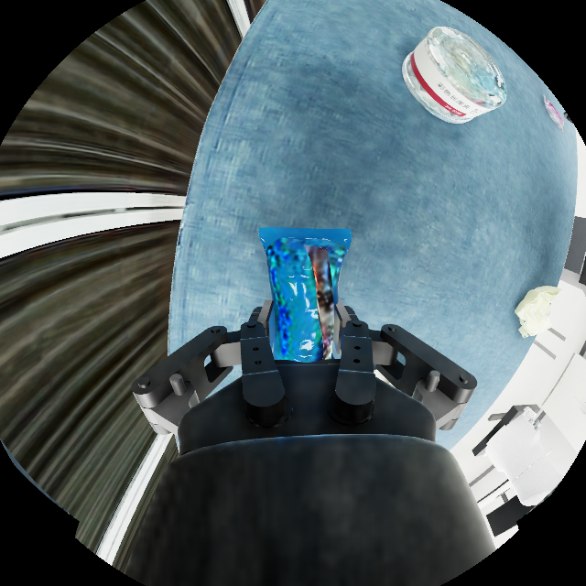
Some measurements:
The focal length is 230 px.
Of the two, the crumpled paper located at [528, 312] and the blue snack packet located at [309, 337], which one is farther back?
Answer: The crumpled paper.
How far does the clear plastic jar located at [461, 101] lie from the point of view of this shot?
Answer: About 10.7 cm.
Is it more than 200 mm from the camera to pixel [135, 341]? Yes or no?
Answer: Yes.
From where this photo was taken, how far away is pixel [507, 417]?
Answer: About 30.9 cm.
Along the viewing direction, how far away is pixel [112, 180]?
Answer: About 19.7 cm.
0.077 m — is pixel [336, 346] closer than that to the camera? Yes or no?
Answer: No.
